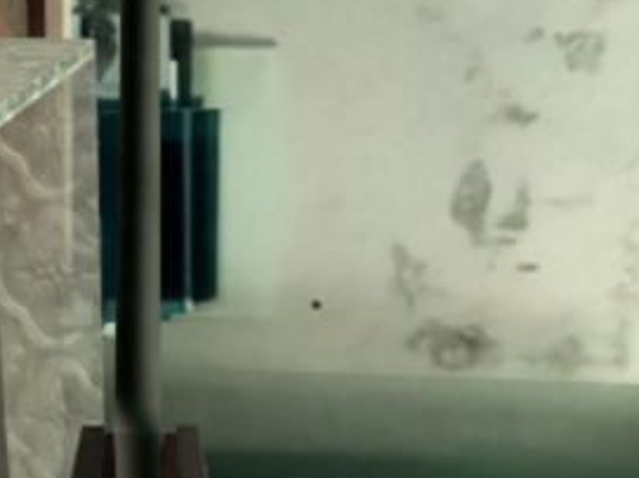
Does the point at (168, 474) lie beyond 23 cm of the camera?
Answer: no
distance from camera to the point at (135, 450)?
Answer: 13.1 cm
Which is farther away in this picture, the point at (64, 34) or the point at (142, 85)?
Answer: the point at (64, 34)
